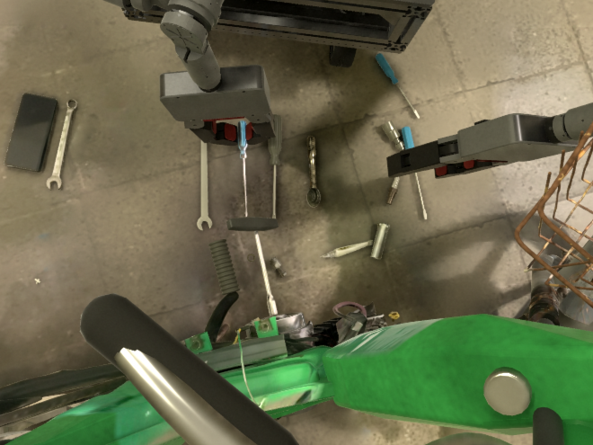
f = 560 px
The silver wrench at column 62, row 152 lies at a distance from pixel column 477, row 48 of about 0.96 m.
Measured from the camera, the silver wrench at column 62, row 152 is 1.20 m away.
The camera sees the silver ratchet handle at column 315, row 199 at a depth of 1.21 m.
From the viewpoint of this photo, the black phone at column 31, row 155 is 1.19 m away.
The distance from the camera to pixel column 477, row 48 is 1.30 m.
The depth of pixel column 567, row 72 is 1.31 m.
The depth at pixel column 63, row 31 is 1.23 m.
The camera sees pixel column 305, row 431 at a depth of 1.18 m.
